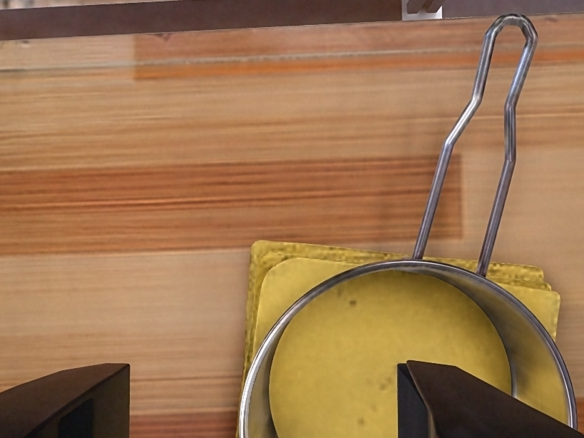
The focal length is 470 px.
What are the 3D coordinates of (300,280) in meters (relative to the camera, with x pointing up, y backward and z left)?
(-0.022, -0.166, -0.003)

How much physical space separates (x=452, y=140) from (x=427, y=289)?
0.186 ft

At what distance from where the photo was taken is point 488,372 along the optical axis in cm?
16.6

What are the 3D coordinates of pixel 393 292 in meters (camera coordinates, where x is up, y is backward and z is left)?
(-0.026, -0.166, -0.036)

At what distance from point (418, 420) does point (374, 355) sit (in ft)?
0.313

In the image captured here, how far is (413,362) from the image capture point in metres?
0.090

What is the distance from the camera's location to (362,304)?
16.6 cm

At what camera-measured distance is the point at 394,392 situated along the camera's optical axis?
0.548ft

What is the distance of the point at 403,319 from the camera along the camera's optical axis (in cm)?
16.6

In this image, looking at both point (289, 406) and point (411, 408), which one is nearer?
point (411, 408)

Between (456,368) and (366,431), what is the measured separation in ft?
0.320

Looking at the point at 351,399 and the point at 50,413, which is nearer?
the point at 50,413

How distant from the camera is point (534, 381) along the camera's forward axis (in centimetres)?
15.4

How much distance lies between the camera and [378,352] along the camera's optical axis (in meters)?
0.167

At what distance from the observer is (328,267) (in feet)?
0.544
